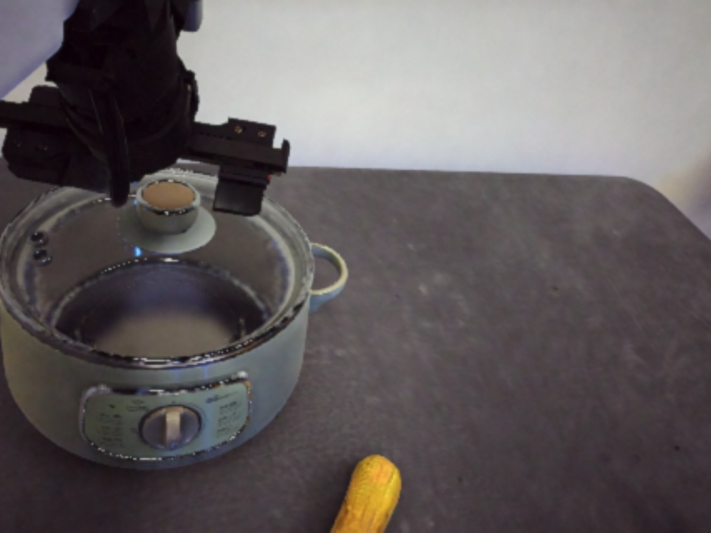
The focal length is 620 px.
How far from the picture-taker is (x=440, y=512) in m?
0.515

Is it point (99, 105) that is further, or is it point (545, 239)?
point (545, 239)

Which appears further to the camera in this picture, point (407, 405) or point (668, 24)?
point (668, 24)

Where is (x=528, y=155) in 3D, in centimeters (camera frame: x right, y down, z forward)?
(27.9, -17.8, 100.9)

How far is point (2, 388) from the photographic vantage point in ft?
1.707

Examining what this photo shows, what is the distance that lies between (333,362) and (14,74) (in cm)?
49.7

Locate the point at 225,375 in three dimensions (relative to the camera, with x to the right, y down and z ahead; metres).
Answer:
(-0.090, 0.076, 0.430)

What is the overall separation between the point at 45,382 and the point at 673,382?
632 millimetres

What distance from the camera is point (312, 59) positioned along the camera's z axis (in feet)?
2.642

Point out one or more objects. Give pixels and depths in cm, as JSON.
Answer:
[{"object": "yellow corn", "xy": [363, 497], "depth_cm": 46.8}, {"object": "green electric pot", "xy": [87, 413], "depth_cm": 41.5}]

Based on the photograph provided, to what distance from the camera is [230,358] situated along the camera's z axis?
423mm

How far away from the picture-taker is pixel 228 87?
31.48 inches

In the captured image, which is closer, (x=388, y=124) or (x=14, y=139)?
(x=14, y=139)

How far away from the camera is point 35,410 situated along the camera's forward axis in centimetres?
44.8

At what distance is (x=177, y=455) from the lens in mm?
445

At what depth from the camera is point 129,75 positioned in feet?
0.850

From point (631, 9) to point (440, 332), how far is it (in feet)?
1.845

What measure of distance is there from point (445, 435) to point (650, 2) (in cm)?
69.6
